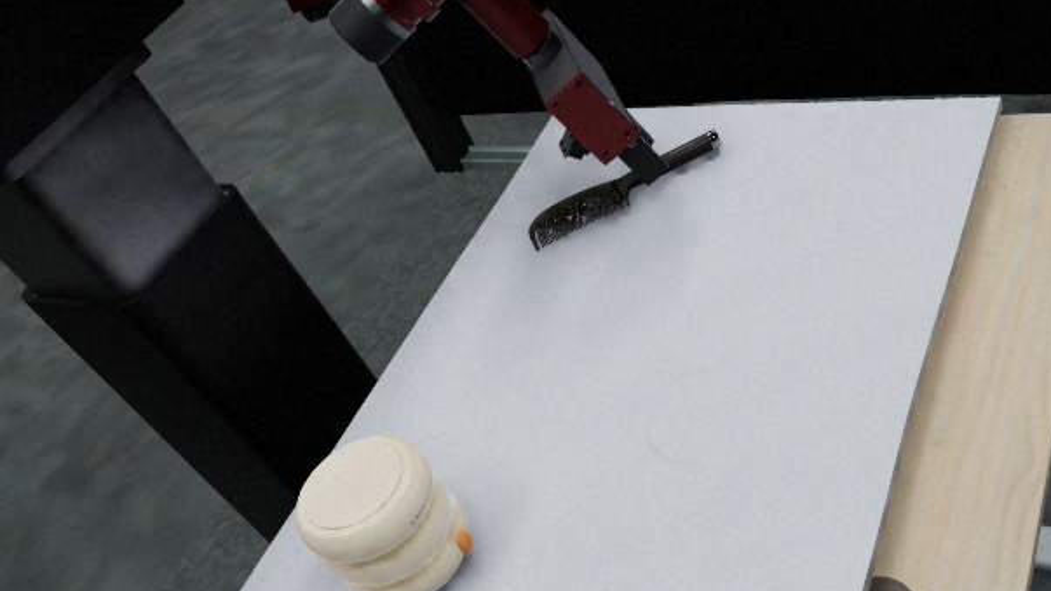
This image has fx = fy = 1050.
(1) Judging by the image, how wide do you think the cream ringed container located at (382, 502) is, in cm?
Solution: About 12.8 cm.
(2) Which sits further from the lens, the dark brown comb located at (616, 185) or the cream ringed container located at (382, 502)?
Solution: The dark brown comb.
